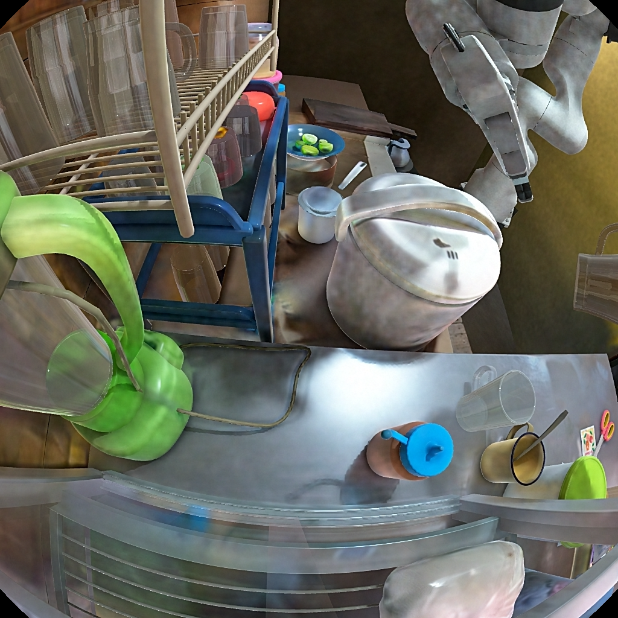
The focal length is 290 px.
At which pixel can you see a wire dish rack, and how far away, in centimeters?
(171, 142), 9.9 centimeters

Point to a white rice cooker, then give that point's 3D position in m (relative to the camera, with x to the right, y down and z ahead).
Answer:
(377,274), at (0.087, -0.043, 0.357)

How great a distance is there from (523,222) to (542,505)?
181.7 cm

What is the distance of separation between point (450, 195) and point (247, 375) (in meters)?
0.380

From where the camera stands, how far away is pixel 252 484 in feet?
1.074

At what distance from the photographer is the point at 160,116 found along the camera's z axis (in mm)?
86

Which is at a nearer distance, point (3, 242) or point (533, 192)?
point (3, 242)

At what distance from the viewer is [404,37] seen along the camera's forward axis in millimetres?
1117

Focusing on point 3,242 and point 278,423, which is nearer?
point 3,242

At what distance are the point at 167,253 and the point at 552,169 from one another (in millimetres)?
1915

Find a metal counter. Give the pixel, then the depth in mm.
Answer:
(417, 508), 304 mm

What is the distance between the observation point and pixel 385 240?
33.8cm

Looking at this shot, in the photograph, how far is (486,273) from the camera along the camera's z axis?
33.8 cm

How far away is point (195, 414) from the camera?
0.320 metres

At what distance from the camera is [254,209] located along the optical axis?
0.267 m

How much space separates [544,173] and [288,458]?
1.932 m

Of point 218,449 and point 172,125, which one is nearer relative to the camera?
point 172,125

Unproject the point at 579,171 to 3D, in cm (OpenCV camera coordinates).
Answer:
(141.7, -72.4, 90.2)

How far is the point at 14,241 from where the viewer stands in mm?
79

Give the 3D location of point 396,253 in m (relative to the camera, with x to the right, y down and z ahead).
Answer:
(0.105, -0.067, 0.332)
